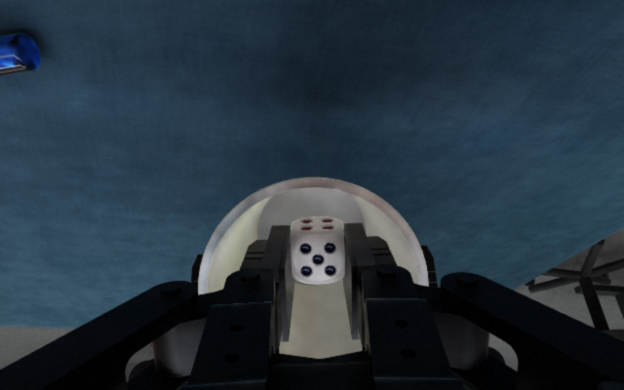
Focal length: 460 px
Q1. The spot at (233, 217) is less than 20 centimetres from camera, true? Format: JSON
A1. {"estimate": true}

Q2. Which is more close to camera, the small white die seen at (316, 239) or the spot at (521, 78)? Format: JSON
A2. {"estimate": "small white die seen at (316, 239)"}

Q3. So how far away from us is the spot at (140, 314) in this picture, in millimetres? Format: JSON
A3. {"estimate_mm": 99}

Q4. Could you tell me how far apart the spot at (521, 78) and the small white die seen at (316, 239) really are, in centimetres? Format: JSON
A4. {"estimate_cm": 13.2}

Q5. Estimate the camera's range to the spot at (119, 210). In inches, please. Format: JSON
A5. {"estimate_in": 11.8}

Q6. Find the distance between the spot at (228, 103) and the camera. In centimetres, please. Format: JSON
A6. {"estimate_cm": 21.8}

